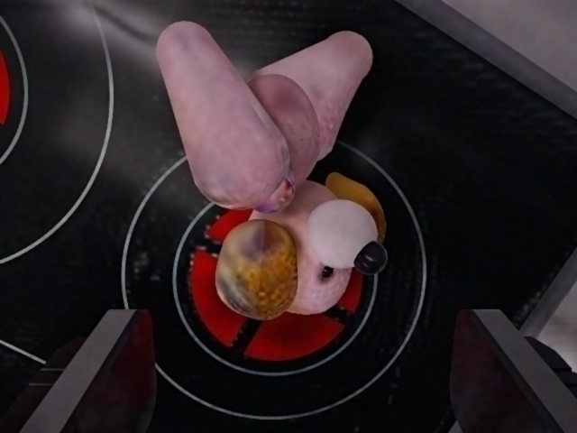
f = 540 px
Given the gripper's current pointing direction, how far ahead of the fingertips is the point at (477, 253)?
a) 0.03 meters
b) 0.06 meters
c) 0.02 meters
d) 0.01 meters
b
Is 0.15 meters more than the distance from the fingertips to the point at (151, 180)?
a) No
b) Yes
b
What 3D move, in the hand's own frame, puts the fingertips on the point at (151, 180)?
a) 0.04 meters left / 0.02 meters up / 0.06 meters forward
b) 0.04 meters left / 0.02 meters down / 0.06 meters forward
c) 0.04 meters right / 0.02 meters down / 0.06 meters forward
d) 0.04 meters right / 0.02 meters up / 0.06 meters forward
a
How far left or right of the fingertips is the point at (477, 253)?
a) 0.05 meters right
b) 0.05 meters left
a
